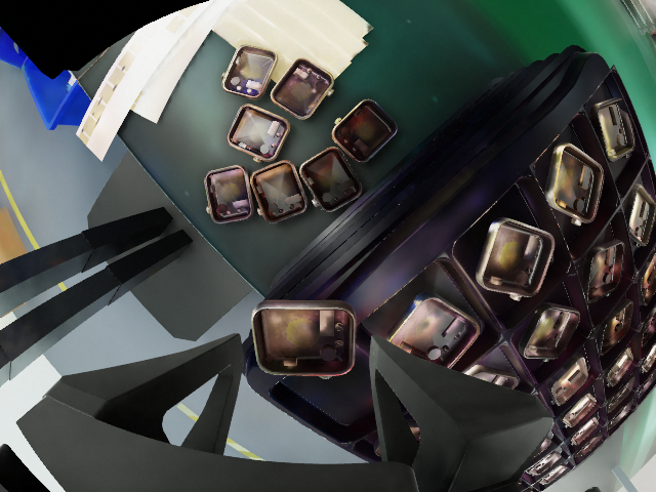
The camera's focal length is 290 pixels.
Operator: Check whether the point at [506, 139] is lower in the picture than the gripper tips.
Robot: no
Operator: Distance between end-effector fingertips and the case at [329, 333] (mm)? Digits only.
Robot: 16
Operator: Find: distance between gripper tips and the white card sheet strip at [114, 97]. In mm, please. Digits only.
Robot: 283
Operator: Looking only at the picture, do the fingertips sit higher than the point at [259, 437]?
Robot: yes
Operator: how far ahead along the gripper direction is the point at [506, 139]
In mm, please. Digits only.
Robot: 25
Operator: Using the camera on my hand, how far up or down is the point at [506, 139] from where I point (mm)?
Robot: up by 89
